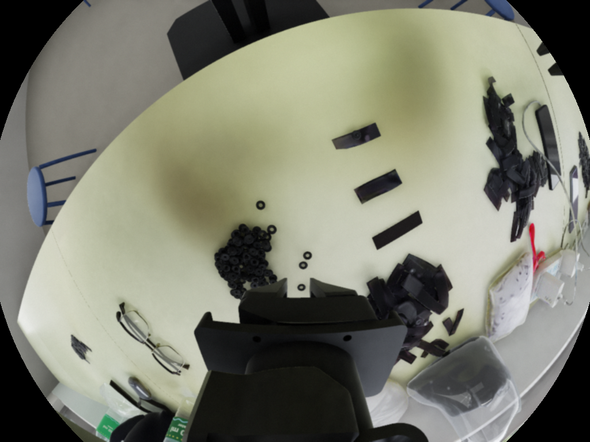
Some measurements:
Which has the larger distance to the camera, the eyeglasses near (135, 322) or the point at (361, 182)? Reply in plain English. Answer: Given the eyeglasses near (135, 322) and the point at (361, 182), the farther one from the lens is the eyeglasses near (135, 322).
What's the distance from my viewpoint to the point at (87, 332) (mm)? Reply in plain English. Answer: The point at (87, 332) is at a depth of 258 mm.
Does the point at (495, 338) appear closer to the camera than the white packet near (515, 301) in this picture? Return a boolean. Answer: false
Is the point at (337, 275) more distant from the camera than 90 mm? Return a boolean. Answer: true
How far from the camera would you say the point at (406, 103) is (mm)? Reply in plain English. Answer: From the viewpoint of this photo, the point at (406, 103) is 165 mm away.
